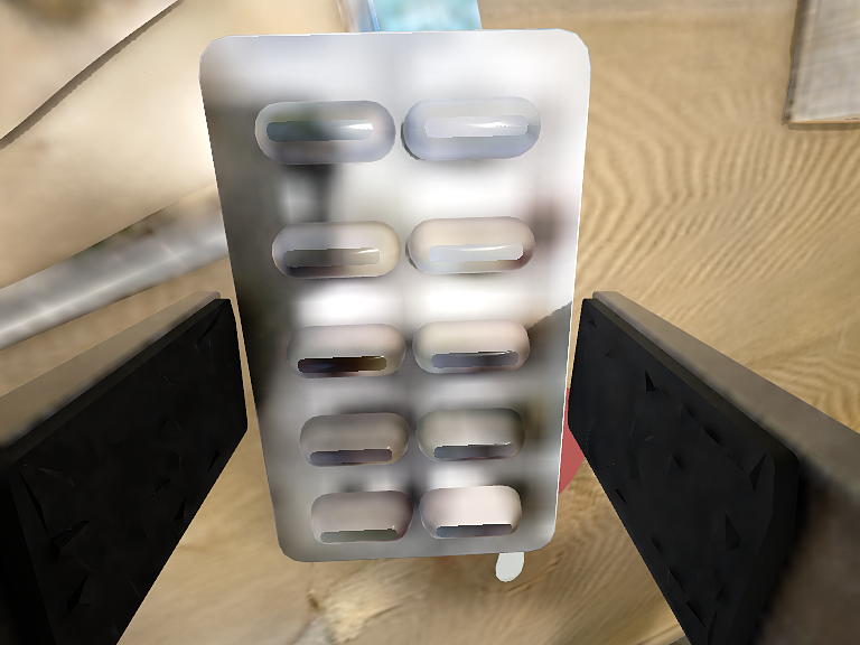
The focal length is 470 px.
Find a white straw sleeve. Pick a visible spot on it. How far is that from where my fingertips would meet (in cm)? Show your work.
Where the fingertips would meet: at (408, 365), depth ≈ 7.9 cm
White straw sleeve: at (175, 230), depth ≈ 18.2 cm
Forward = object depth - fingertip depth = 18.2 - 7.9 = 10.3 cm
Right of the fingertips ≈ -9.5 cm
Down from the fingertips ≈ -4.3 cm
Straight-line distance = √(forward² + right² + down²) = √(10.3² + (-9.5)² + (-4.3)²) = 14.7 cm
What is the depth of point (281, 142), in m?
0.06
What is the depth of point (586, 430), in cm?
7.5
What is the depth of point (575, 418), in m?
0.08
